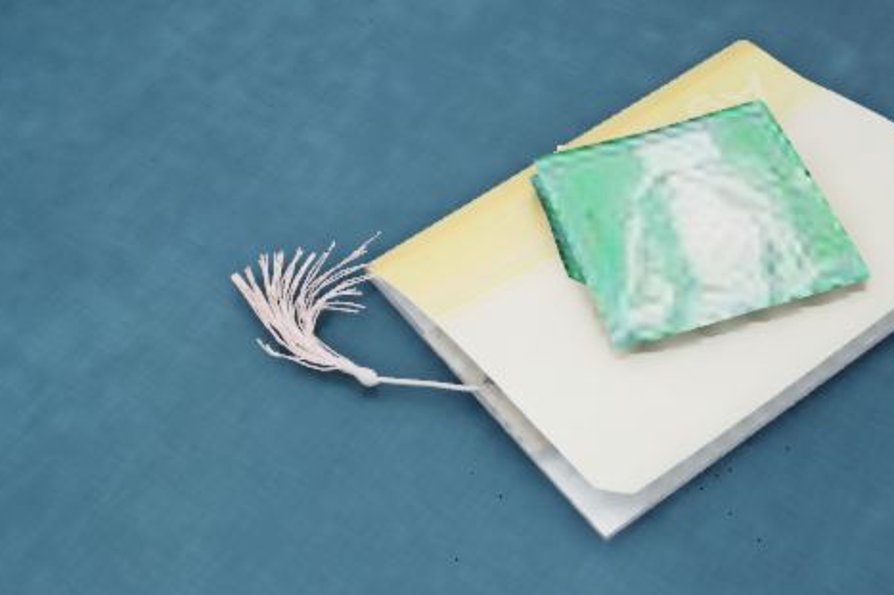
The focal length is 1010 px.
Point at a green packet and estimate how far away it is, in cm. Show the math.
Pixel: (632, 201)
Endpoints: (574, 254), (817, 185)
Span in the image = √((817 − 574)² + (254 − 185)²) = 253 px
True span ≈ 9.7 cm
Depth = focal length × true span ÷ span in the image = 1010 × 9.7 ÷ 253 = 38.7 cm
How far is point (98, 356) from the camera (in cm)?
41.0
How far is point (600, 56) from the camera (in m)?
0.470
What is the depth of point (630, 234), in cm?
37.9
